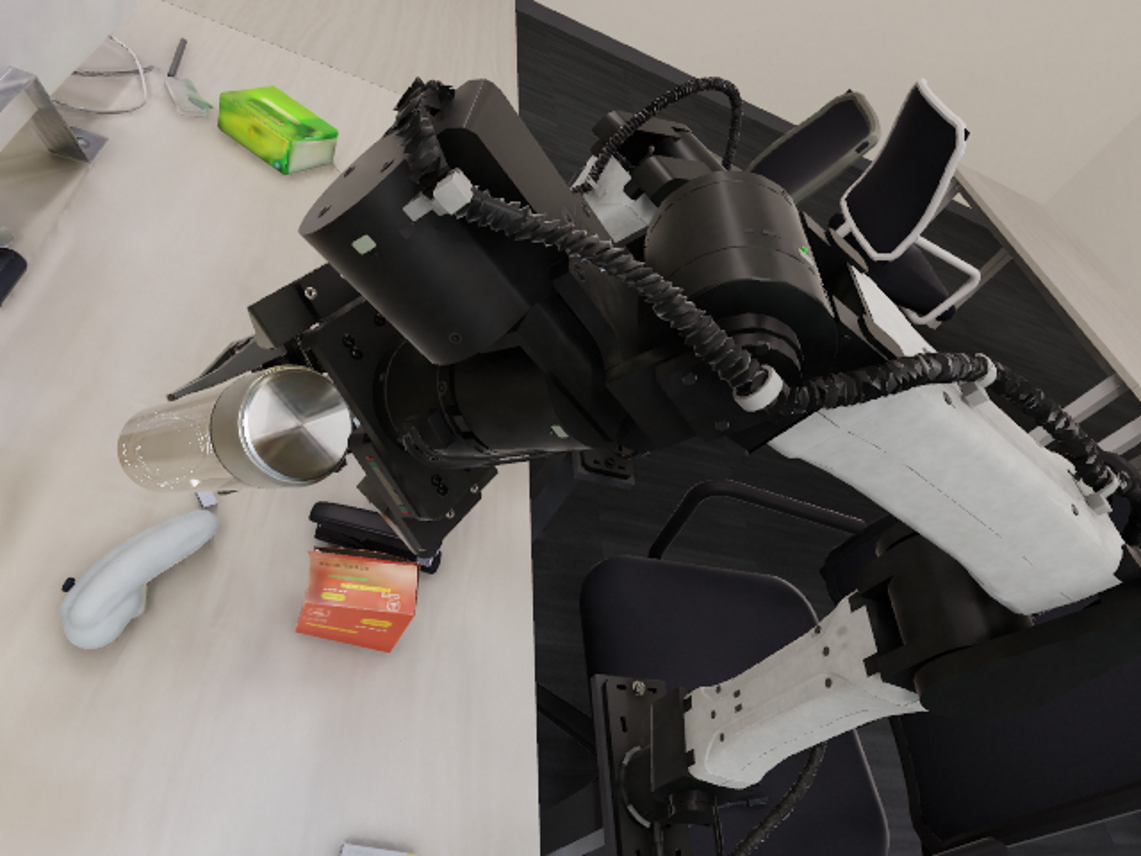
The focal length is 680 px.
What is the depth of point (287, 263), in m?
0.88
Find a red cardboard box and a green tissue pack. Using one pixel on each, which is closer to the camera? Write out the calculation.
Red cardboard box: pixel (348, 607), depth ~ 55.5 cm
Green tissue pack: pixel (282, 118), depth ~ 97.5 cm
Comparison: 55.5 < 97.5
Closer: red cardboard box
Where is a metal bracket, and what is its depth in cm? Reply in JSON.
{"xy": [68, 138], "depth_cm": 78.2}
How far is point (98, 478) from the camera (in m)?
0.61
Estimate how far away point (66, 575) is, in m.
0.55
